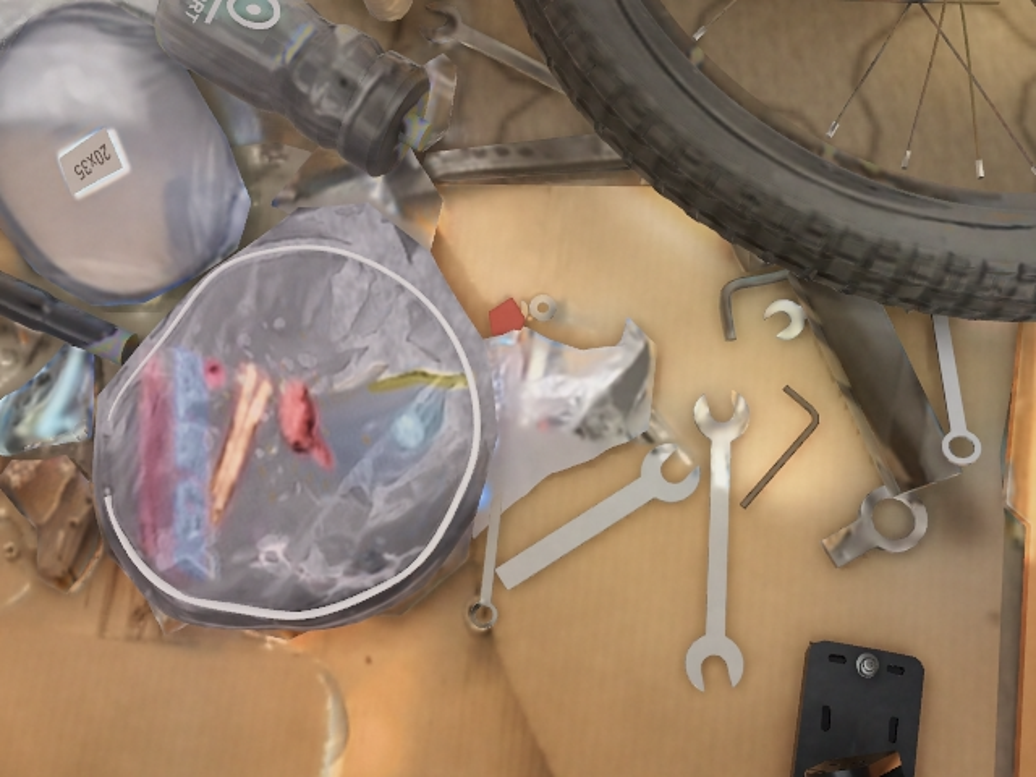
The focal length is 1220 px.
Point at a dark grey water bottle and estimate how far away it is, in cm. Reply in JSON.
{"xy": [390, 93], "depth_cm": 74.4}
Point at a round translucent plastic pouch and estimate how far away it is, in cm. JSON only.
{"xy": [232, 410], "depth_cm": 77.8}
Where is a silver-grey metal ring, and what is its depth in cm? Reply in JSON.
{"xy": [870, 538], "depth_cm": 75.9}
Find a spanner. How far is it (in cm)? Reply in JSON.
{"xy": [507, 572], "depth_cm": 76.6}
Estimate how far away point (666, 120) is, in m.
0.700
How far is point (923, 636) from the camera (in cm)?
75.3
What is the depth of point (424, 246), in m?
0.798
